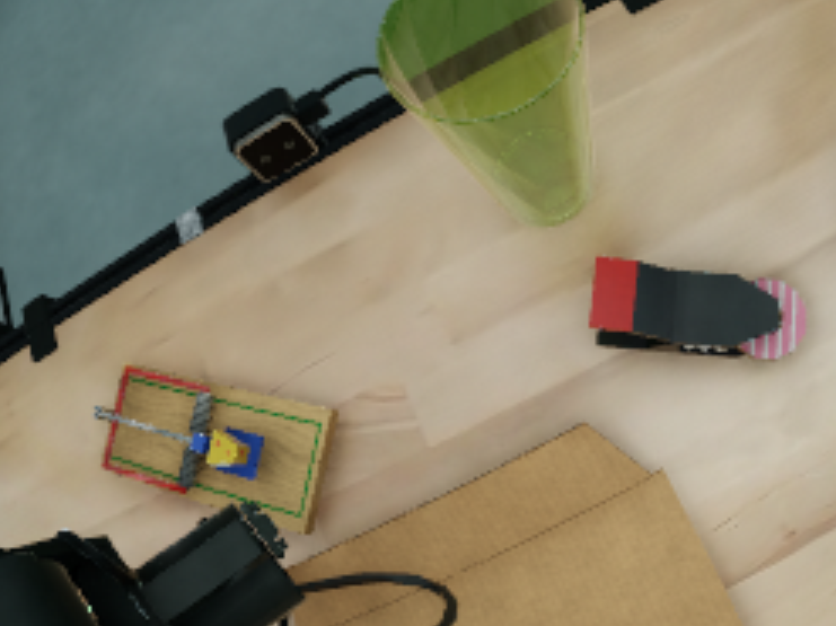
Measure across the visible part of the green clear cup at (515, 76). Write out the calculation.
Physical size ≈ 8.1 cm
Edges: (443, 146), (585, 10)
Apparent size = √((585 − 443)² + (146 − 10)²) = 197 px
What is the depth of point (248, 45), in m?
1.659
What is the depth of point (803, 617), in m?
0.333
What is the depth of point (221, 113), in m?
1.625
